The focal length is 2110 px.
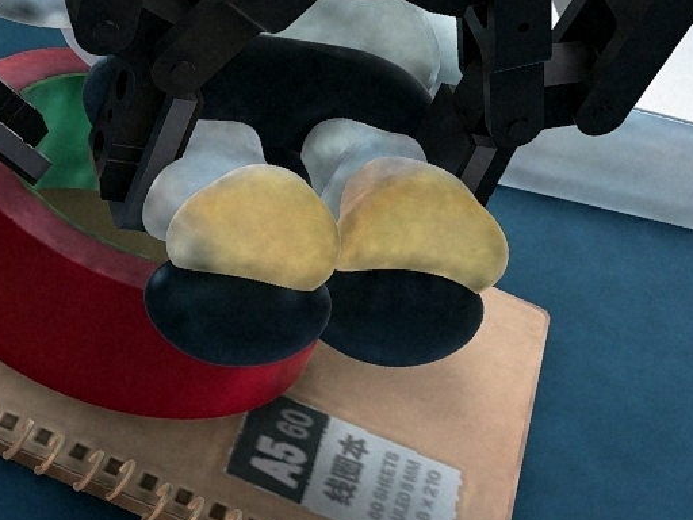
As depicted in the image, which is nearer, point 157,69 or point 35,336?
point 157,69

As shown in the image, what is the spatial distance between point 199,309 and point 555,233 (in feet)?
0.807

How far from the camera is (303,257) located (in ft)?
1.370

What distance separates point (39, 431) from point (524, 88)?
0.134 m

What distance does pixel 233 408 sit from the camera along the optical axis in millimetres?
504

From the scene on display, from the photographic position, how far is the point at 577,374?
0.585 metres

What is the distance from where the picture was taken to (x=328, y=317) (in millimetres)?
434

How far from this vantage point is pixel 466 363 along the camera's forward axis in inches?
22.07

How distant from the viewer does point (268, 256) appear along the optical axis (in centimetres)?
41.5

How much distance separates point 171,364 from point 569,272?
0.180 meters

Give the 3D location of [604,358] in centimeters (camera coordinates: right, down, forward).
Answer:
(7.3, 2.8, 59.7)

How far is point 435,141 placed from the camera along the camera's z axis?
0.466 metres

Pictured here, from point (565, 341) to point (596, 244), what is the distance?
0.060 metres

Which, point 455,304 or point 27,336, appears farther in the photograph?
point 27,336

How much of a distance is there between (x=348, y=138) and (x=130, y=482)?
91 millimetres

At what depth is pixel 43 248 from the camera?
1.549ft

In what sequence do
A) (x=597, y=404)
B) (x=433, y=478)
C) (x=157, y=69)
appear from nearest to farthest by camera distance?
(x=157, y=69) < (x=433, y=478) < (x=597, y=404)

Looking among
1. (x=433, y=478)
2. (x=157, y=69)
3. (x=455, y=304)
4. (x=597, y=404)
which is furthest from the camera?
(x=597, y=404)

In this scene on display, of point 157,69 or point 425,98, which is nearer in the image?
point 157,69

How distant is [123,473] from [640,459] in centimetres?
15.6

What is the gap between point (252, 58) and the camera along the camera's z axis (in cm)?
45.8

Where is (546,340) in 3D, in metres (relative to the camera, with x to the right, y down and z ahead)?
(0.056, 0.023, 0.594)

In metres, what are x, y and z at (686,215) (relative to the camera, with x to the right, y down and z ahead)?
(0.109, -0.014, 0.673)
